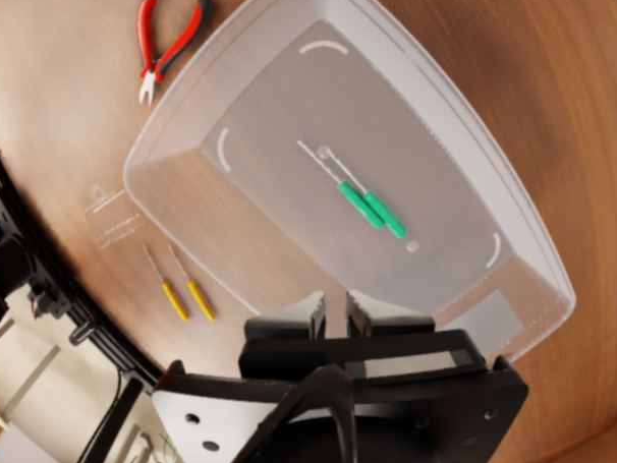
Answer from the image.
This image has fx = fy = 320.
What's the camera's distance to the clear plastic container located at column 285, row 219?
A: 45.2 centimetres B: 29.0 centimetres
B
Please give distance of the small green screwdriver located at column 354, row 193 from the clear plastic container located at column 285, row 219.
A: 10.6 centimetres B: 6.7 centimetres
B
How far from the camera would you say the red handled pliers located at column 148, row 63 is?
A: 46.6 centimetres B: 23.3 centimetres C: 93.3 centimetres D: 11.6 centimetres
B
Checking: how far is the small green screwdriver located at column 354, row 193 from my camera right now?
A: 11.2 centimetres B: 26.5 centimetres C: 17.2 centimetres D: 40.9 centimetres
B
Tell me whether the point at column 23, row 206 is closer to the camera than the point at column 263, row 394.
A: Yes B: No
B
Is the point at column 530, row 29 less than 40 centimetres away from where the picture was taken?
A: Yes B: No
A
